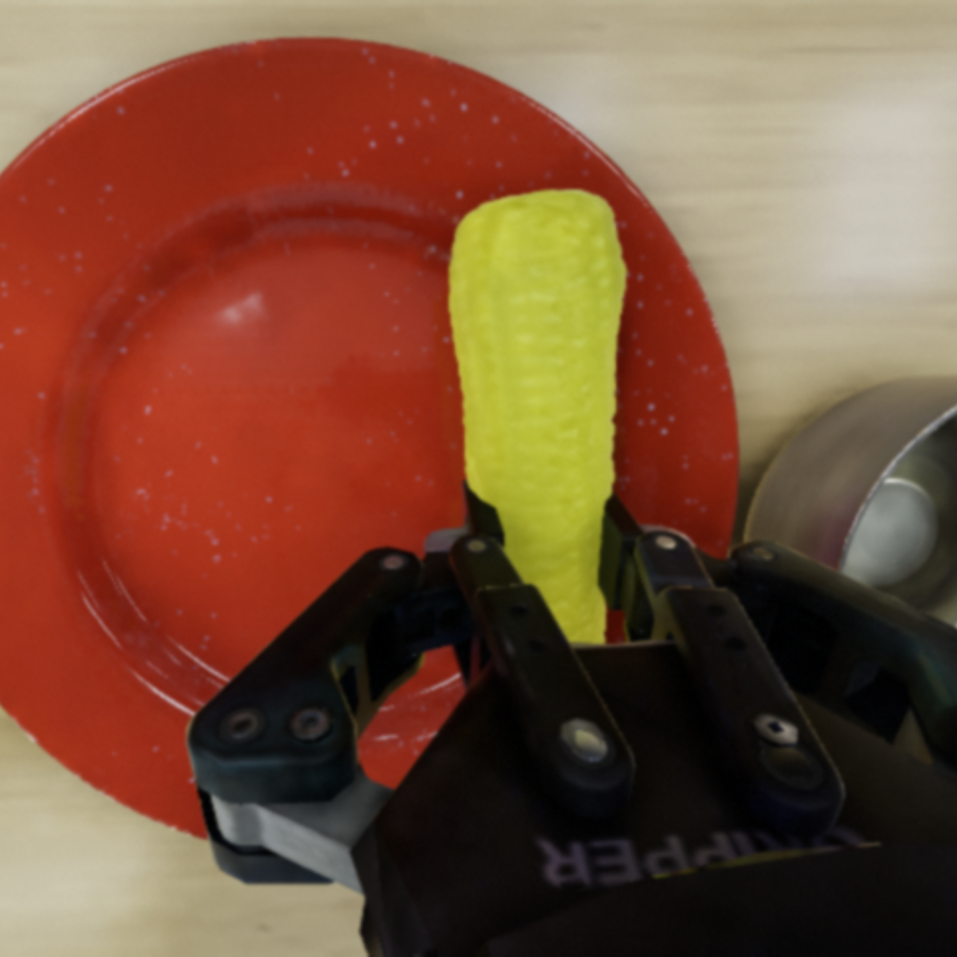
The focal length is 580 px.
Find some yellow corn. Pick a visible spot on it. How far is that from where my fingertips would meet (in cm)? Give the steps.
Where the fingertips would meet: pixel (531, 505), depth: about 17.4 cm
Yellow corn: pixel (539, 411), depth: about 13.8 cm
Ahead = object depth - fingertip depth = 13.8 - 17.4 = -3.6 cm
Right of the fingertips: about -0.4 cm
Down from the fingertips: about -2.4 cm
Straight-line distance = sqrt(ahead^2 + right^2 + down^2) = sqrt((-3.6)^2 + (-0.4)^2 + (-2.4)^2) = 4.3 cm
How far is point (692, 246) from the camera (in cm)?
19.3
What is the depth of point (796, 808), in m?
0.067
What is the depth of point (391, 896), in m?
0.065
